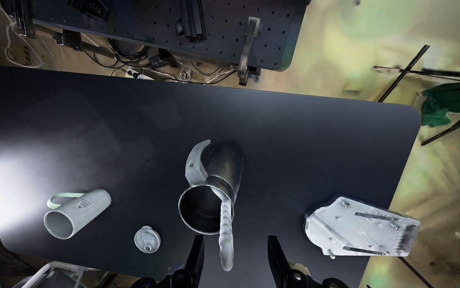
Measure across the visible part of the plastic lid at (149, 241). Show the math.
Real size: about 8.7 cm
Edges: (138, 230), (157, 249)
Size in pixels = sqrt((157 - 138)^2 + (249 - 230)^2) = 27 px
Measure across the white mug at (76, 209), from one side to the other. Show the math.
Real size: about 11.8 cm
Edges: (62, 192), (87, 223)
Size in pixels = sqrt((87 - 62)^2 + (223 - 192)^2) = 40 px
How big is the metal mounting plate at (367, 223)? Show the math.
Real size: about 29.2 cm
Edges: (304, 215), (410, 249)
Size in pixels = sqrt((410 - 304)^2 + (249 - 215)^2) = 111 px
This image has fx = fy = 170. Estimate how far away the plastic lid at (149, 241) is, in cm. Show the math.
Depth = focal length * real size / size in pixels = 170 * 8.7 / 27 = 54.8 cm
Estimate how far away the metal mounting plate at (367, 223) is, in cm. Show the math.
Depth = focal length * real size / size in pixels = 170 * 29.2 / 111 = 44.7 cm
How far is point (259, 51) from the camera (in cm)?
34.8
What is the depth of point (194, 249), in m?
0.125
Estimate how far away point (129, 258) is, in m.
0.592
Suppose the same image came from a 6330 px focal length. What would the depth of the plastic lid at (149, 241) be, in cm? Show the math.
Depth = focal length * real size / size in pixels = 6330 * 8.7 / 27 = 2039.7 cm
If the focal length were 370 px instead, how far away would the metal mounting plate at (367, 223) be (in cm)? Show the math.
Depth = focal length * real size / size in pixels = 370 * 29.2 / 111 = 97.3 cm
